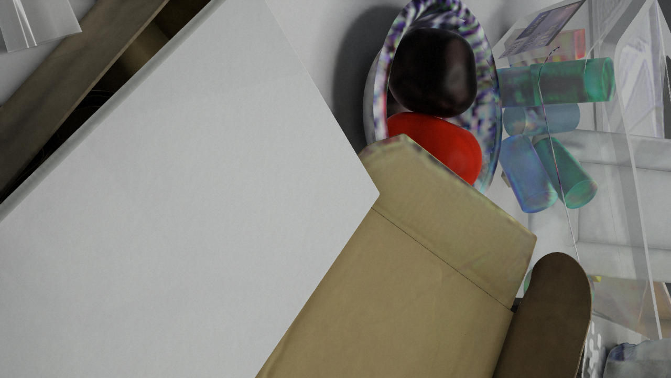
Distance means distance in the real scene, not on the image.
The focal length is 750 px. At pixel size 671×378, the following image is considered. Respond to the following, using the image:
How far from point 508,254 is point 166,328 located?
0.199 metres

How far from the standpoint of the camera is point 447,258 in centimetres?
38.3

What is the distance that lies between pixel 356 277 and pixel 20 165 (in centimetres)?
16.8

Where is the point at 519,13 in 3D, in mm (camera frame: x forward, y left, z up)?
(637, -156, 149)

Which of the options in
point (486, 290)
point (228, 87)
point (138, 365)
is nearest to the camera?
point (138, 365)

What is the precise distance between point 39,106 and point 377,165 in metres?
0.165

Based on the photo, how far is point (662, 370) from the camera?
38.5 centimetres

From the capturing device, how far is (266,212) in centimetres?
29.0

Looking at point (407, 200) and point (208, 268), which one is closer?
point (208, 268)

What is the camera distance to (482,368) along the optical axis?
0.374 m

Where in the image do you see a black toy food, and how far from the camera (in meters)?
(450,72), 0.434 meters

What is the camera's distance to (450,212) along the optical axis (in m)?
0.381

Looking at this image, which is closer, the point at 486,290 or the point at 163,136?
the point at 163,136

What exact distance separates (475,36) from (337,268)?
219mm

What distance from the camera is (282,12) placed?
0.398m

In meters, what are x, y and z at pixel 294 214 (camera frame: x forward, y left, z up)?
(0.301, 0.017, -0.010)

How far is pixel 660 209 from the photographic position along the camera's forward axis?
2.072ft

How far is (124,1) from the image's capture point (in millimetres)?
295
